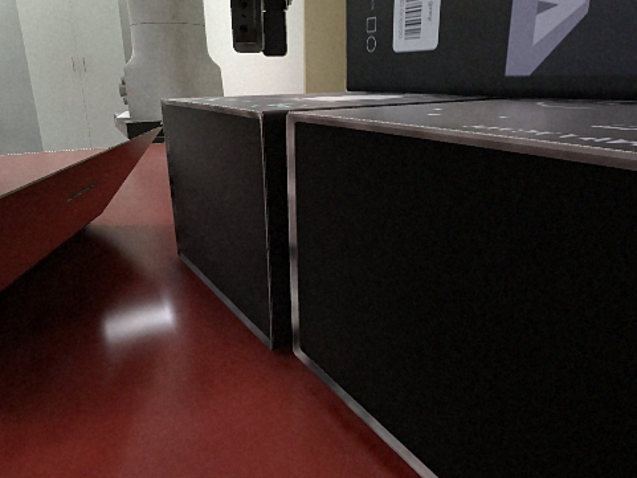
Input: In this image, which is closer: the point at (x=315, y=115) or the point at (x=421, y=0)?
Output: the point at (x=315, y=115)
Input: Which is farther out, the point at (x=556, y=441) or the point at (x=376, y=322)?
Output: the point at (x=376, y=322)
Input: depth of the point at (x=473, y=50)
Output: 0.167 metres
Input: How far back from the lens is the point at (x=321, y=392)?
Output: 0.129 metres
Input: The point at (x=449, y=199): less than 0.037 metres from camera? Yes or no?
Output: no
